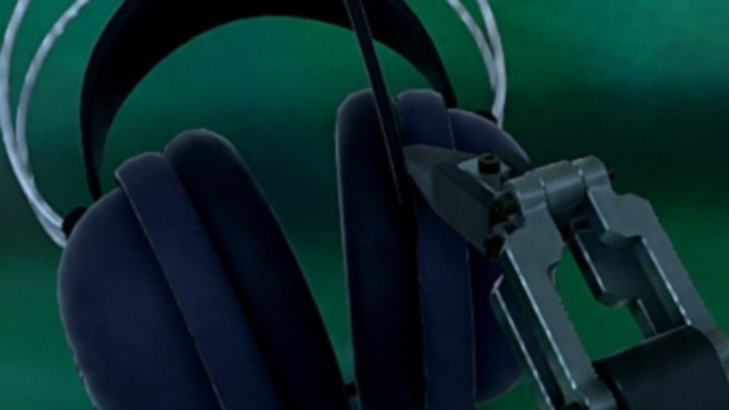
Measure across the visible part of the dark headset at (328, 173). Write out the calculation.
True span ≈ 12.9 cm
Endpoints: (60, 258), (503, 118)
Apparent span = √((503 − 60)² + (258 − 118)²) = 465 px
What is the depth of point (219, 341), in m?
0.279
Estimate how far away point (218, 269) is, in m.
0.284
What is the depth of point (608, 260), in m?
0.249
